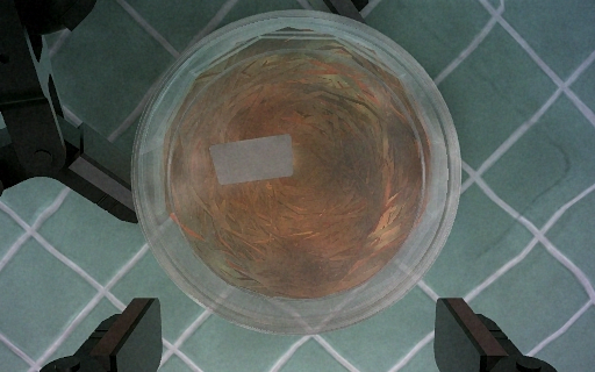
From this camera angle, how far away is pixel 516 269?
8.18 inches

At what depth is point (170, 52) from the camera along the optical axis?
0.19 metres

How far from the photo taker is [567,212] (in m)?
0.20

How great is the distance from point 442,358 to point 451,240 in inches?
2.66

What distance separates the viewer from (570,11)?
7.43 inches

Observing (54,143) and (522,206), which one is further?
(522,206)

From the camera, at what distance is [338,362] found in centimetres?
21.5

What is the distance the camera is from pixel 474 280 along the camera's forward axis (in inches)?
8.21

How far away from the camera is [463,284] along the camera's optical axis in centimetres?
20.9

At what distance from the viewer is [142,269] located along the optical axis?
8.14 inches

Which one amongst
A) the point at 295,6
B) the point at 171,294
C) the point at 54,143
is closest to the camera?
the point at 54,143

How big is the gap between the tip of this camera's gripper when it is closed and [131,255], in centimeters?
8.3

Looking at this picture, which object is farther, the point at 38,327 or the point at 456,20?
the point at 38,327

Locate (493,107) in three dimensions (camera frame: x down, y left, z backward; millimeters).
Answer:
(-31, -76, -195)

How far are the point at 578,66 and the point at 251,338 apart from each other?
170 mm

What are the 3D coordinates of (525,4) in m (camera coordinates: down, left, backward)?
(-0.068, -0.086, -0.188)

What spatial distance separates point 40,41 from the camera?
145 millimetres

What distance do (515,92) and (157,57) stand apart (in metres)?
0.14

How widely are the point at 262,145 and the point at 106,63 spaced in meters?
0.09

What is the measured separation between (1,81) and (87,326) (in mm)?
123

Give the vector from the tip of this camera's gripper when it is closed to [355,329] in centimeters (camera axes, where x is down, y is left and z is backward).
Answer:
(1.8, -2.4, -5.1)

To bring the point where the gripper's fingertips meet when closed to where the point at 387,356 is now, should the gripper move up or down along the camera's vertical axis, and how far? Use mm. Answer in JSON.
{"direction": "down", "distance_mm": 30}

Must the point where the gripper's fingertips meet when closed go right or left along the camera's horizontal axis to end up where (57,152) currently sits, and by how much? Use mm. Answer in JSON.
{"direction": "left", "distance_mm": 68}

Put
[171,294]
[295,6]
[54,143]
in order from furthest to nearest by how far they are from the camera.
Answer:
[171,294] > [295,6] > [54,143]

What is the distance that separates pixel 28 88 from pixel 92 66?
2.77 inches

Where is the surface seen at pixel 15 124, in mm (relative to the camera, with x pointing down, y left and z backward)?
(-16, 76, -134)

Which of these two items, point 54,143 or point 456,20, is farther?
point 456,20
